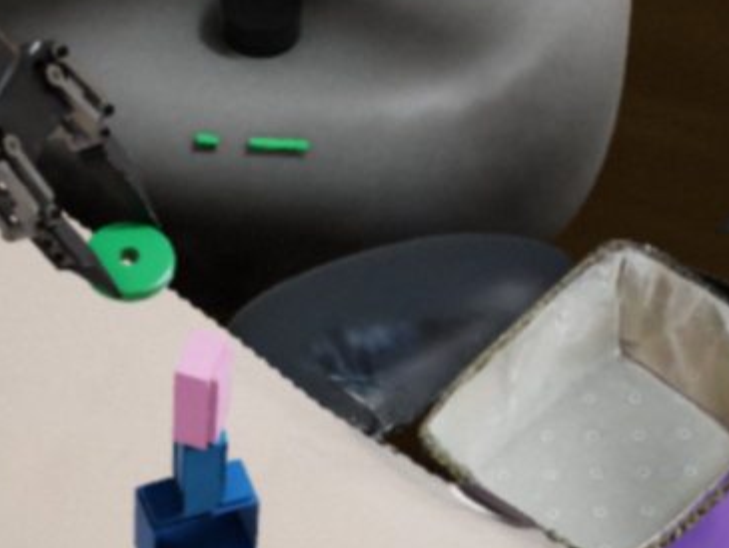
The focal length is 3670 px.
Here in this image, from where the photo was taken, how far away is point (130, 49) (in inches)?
104.63

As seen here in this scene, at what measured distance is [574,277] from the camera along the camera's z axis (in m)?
2.542

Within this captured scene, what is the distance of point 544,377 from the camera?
8.394 feet

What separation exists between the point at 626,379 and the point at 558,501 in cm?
11.7

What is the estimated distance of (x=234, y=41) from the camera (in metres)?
2.651

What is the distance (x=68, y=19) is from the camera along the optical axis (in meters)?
2.673

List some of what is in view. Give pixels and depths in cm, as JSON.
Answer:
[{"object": "hollow blue toy", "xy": [176, 543], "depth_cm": 210.3}, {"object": "basket", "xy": [608, 361], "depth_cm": 260.4}, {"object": "green disc", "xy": [136, 243], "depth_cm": 194.4}, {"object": "blue toy brick", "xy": [186, 465], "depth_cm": 201.2}, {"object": "pink toy brick", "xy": [196, 405], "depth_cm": 197.2}]

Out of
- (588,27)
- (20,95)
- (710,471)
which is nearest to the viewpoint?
(20,95)

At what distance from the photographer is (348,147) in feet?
8.661

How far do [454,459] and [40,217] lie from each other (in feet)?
2.085

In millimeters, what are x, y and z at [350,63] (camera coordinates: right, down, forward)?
(-10, -152, 2657)

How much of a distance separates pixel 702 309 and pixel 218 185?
365 millimetres

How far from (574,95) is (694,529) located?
36.0 cm

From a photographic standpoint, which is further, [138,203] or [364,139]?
[364,139]

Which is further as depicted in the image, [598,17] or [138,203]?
[598,17]

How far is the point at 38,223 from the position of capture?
187.1 cm

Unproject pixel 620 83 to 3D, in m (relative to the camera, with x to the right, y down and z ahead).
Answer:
(0.194, -0.145, 2.799)

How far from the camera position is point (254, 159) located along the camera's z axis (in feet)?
8.663
